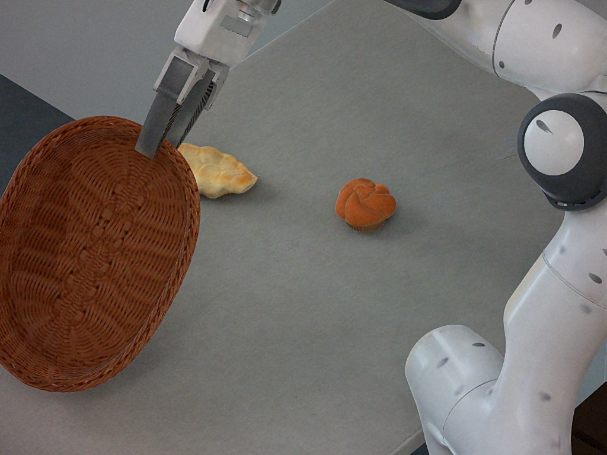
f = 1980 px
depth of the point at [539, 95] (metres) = 2.1
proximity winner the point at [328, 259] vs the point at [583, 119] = point at [583, 119]
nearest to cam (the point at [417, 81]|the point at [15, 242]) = point at [15, 242]
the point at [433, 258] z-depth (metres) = 2.6
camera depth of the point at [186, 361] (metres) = 2.5
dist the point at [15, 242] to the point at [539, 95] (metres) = 0.7
